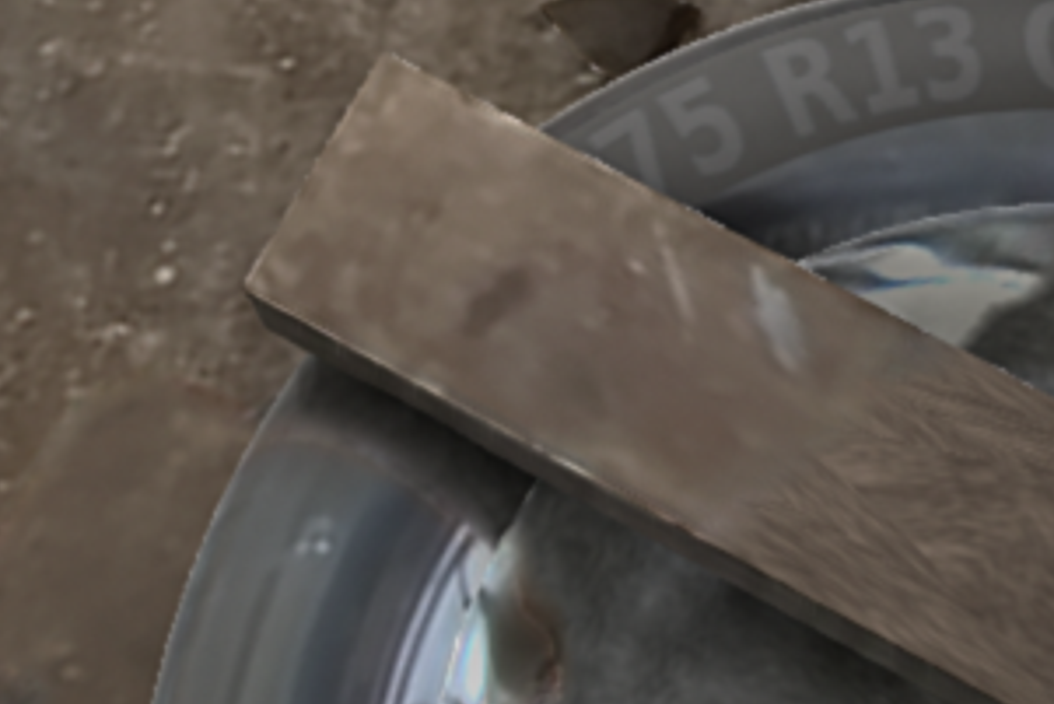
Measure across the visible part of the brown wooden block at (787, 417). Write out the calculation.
True size ~ 9.0 cm
Endpoints: (706, 566), (855, 294)
Size in the image = sqrt((855 - 706)**2 + (566 - 294)**2) = 310 px
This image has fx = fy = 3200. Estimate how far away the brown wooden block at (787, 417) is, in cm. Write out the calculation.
Distance from the camera = focal length * true size / size in the image = 3200 * 9.0 / 310 = 92.9 cm
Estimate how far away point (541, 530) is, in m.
0.96
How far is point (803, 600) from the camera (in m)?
0.92
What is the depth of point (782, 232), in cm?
98.8
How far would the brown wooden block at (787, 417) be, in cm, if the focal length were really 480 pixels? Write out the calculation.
Distance from the camera = focal length * true size / size in the image = 480 * 9.0 / 310 = 13.9 cm
